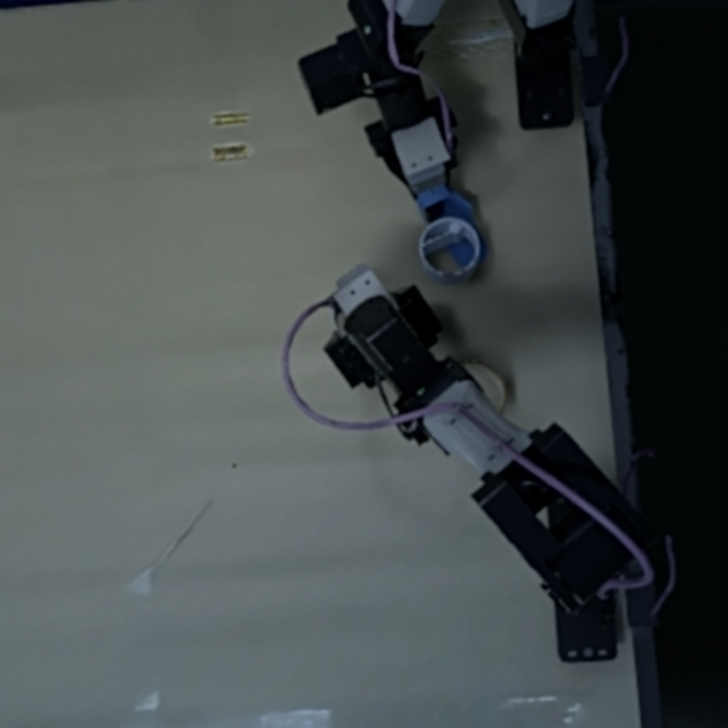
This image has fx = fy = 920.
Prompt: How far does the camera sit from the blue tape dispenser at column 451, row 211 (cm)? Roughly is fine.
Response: about 120 cm

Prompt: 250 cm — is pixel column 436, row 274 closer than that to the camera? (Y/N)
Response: Y

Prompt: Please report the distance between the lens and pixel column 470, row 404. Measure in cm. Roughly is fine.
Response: about 84 cm

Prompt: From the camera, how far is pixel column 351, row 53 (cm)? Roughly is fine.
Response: about 101 cm

